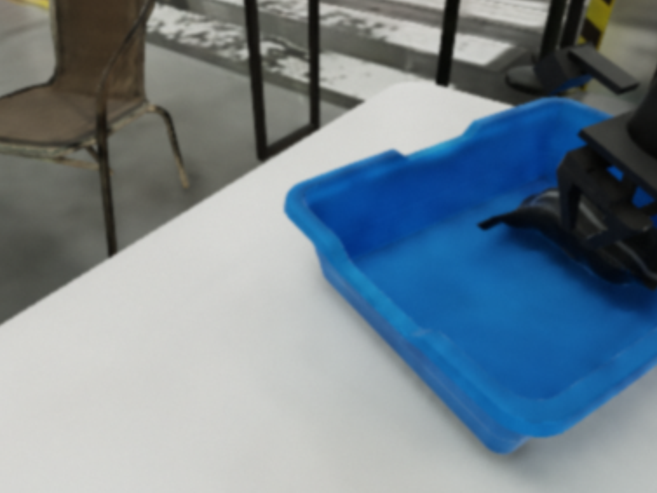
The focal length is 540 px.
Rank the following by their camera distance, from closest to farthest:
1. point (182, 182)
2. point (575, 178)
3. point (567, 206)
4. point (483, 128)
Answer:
1. point (575, 178)
2. point (567, 206)
3. point (483, 128)
4. point (182, 182)

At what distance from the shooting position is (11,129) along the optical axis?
1.329 metres

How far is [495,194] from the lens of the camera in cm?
52.4

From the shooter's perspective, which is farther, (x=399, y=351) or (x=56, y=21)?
(x=56, y=21)

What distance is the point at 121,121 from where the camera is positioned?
1.360m

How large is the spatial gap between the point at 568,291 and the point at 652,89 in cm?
16.2

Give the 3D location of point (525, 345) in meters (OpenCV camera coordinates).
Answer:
(0.138, 0.069, 0.386)

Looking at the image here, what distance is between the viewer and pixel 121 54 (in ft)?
3.964

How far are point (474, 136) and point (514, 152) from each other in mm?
60

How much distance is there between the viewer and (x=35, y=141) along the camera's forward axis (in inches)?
50.08

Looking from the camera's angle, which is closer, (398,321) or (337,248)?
(398,321)

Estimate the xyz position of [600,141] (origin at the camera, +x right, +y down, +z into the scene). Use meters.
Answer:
(0.173, -0.067, 0.346)

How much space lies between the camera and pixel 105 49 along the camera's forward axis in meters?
1.530

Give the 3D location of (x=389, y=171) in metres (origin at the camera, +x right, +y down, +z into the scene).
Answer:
(0.050, -0.061, 0.440)

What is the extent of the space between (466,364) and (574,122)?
33.7cm

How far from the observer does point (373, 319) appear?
0.381 metres

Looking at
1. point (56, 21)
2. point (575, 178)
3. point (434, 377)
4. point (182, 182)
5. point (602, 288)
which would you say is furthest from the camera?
point (182, 182)

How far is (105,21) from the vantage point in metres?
1.511

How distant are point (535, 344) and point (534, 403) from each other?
0.134m

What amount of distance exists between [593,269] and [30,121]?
1.415 m

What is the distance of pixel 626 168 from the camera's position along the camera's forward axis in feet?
1.098

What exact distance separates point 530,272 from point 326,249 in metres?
0.189

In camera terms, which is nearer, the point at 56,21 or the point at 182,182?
the point at 56,21
